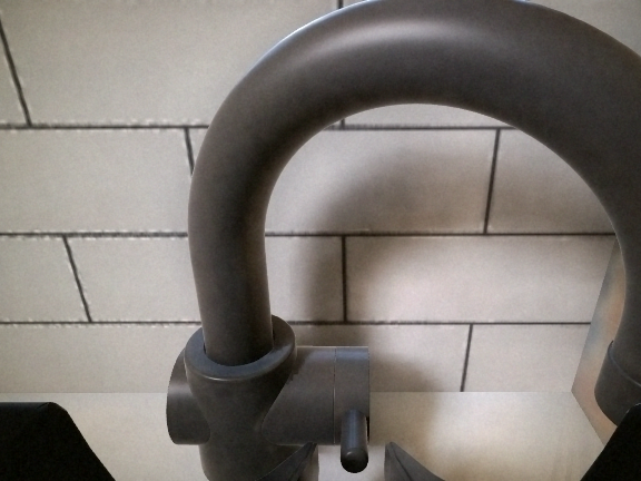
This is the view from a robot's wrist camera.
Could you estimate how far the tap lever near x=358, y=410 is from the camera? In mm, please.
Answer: 135 mm
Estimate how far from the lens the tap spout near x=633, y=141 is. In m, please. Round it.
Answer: 0.07 m
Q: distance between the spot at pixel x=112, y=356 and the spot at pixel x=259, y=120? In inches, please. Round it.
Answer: 5 in
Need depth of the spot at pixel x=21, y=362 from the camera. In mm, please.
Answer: 192 mm
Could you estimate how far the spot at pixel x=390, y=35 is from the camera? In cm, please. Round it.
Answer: 8 cm
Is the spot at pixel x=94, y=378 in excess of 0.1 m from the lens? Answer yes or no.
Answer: Yes
